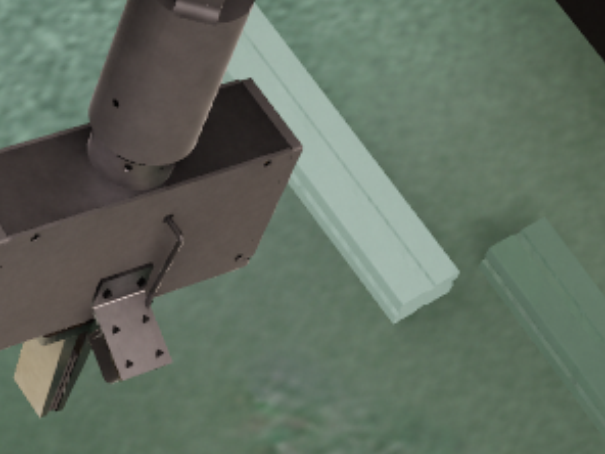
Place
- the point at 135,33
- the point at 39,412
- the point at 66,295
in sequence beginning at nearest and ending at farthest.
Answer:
the point at 135,33 < the point at 66,295 < the point at 39,412

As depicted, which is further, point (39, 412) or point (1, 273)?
point (39, 412)

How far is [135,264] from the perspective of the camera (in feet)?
3.408

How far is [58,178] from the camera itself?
0.989 m

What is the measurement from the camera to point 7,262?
0.973 m

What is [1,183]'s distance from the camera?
978mm

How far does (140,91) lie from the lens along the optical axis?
0.951m

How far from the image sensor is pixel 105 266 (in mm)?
1024

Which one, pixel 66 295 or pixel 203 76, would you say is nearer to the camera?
pixel 203 76

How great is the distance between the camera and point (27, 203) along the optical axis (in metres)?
0.975

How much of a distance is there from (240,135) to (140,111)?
8.7 cm

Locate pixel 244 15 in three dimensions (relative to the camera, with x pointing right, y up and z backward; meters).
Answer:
(-0.022, 0.081, -0.931)

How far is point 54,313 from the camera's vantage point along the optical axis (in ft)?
3.380

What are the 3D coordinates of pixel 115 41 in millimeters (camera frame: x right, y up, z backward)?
(-74, 73, -956)

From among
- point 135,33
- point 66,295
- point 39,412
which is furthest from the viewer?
point 39,412

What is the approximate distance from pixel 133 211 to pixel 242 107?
79mm

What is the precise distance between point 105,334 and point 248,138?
10.5cm

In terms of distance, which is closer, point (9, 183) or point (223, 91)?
point (9, 183)

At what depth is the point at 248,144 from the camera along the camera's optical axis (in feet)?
3.397

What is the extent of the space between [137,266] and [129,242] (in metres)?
0.024

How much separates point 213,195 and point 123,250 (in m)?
0.045

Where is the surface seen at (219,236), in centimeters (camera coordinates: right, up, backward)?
(-3.6, -0.4, -106.4)

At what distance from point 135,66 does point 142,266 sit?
4.93 inches
